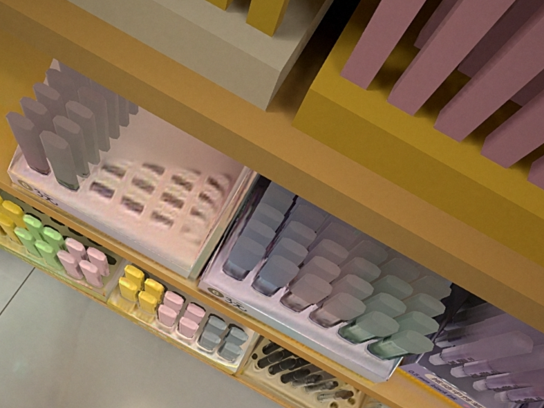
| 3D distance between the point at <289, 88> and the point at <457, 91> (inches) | 3 |
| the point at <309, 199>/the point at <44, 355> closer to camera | point at <309, 199> |
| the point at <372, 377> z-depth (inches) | 17 |
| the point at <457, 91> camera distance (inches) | 10 |
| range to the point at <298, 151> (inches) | 10 |
